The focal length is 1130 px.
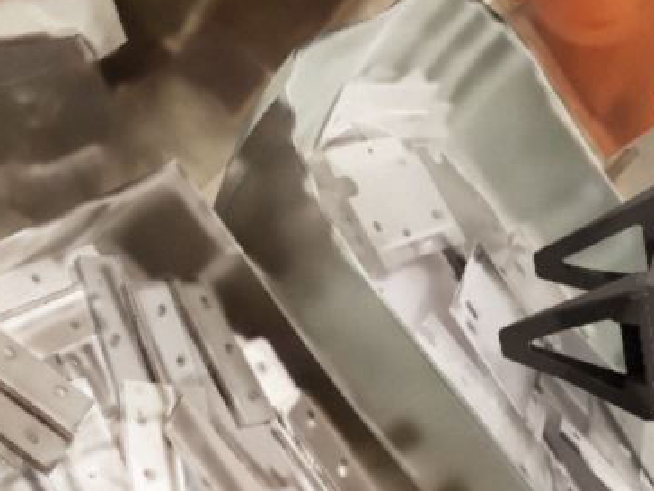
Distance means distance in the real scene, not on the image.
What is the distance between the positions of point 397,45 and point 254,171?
0.18 metres

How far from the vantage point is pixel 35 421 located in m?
0.40

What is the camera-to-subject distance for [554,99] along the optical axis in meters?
0.64

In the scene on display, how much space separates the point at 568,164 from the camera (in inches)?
25.82

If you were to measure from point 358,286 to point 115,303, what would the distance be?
0.319ft

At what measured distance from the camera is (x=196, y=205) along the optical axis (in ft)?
1.55

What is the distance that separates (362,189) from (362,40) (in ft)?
0.28

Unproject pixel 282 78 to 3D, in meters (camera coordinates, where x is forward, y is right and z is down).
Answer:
(0.486, -0.019, -0.072)

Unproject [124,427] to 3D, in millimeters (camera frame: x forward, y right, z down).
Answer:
(422, -76, 68)

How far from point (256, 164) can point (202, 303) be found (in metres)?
0.06

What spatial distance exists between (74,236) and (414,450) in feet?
0.55

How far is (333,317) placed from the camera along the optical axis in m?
0.47

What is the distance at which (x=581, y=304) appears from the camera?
1.646ft

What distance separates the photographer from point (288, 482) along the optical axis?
49.7 cm

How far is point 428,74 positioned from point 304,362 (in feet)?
0.78

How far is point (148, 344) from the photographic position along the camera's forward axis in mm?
447

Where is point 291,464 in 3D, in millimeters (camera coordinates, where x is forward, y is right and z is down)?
(458, -14, 90)

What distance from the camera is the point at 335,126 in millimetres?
637
